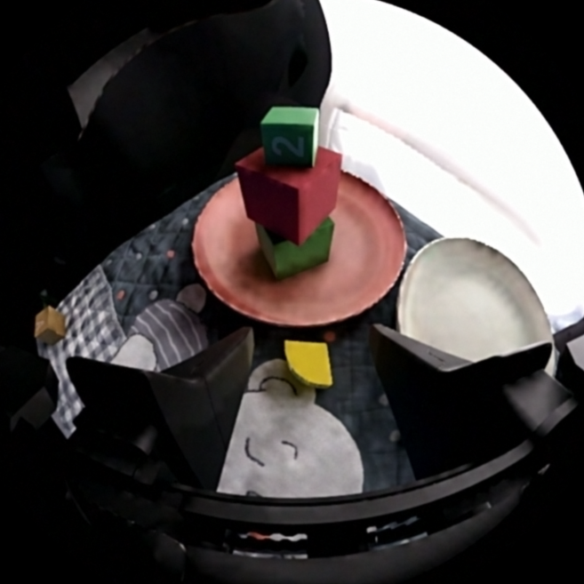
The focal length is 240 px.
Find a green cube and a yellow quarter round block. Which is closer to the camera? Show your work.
Green cube: pixel (288, 265), depth ≈ 19.1 cm
Yellow quarter round block: pixel (300, 362), depth ≈ 14.9 cm
Compare the depths: 14.9 < 19.1
Closer: yellow quarter round block
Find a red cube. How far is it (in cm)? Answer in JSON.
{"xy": [309, 196], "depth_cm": 13.4}
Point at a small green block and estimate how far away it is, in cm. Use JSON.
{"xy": [301, 124], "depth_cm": 10.5}
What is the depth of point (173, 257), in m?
0.235
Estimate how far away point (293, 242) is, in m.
0.161
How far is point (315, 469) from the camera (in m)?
0.135
